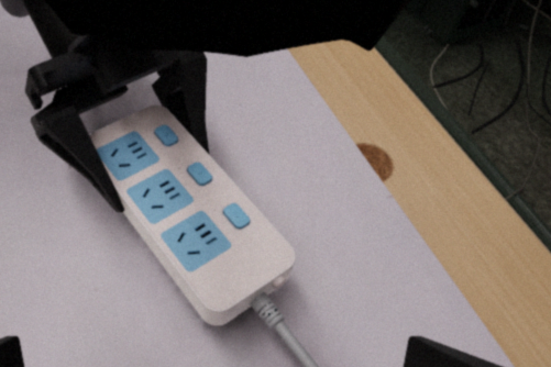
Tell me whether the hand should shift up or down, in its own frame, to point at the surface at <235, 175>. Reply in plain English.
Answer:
Move the gripper down.
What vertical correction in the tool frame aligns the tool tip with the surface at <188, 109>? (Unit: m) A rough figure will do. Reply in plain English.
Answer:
Shift 0.03 metres up to line up.
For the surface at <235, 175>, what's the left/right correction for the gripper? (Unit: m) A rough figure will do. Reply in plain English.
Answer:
It's 0.02 metres right.
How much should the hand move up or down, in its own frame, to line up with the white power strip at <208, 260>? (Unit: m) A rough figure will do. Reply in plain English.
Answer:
Shift 0.05 metres down.
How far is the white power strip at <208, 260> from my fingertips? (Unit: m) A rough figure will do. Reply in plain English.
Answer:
0.17 metres, roughly.
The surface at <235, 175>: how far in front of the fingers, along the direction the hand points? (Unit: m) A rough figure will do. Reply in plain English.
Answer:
0.28 metres from the fingertips.
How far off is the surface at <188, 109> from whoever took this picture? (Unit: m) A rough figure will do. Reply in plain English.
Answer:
I'd estimate 0.33 metres.
